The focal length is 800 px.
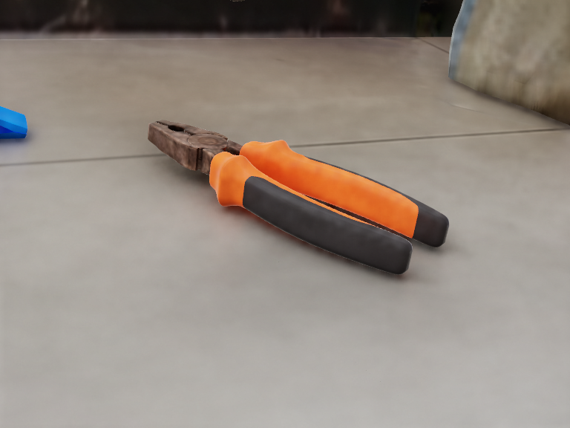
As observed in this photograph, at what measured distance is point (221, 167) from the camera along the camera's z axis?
1.181 ft

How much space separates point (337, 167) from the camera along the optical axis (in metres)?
0.375

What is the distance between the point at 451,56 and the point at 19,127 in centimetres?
33.3

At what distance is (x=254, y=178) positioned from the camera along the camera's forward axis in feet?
1.162

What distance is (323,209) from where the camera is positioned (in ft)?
1.095

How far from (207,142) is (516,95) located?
0.267 metres

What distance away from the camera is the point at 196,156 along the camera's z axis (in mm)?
384

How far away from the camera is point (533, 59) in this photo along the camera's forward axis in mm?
542

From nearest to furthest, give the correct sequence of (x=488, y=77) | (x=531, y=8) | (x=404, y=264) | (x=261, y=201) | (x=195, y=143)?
1. (x=404, y=264)
2. (x=261, y=201)
3. (x=195, y=143)
4. (x=531, y=8)
5. (x=488, y=77)

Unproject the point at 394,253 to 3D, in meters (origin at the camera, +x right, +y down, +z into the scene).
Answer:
(0.044, 0.016, 0.321)

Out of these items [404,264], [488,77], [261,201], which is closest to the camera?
[404,264]

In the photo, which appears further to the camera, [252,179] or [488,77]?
[488,77]

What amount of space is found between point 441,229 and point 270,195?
7.5cm

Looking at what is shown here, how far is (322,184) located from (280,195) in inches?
1.49

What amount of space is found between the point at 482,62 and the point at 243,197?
0.288 metres

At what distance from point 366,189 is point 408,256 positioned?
0.175 ft

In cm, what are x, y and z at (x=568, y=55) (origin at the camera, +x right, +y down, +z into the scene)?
(18.5, -10.3, 52.2)

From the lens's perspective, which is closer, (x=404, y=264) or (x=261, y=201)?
(x=404, y=264)

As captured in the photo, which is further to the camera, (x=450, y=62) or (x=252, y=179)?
(x=450, y=62)

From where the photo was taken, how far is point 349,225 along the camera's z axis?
32.7 cm

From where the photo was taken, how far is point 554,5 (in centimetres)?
52.5

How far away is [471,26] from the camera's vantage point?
58.6cm

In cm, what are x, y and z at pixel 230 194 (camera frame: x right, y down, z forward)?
(-2.5, -0.9, 36.2)
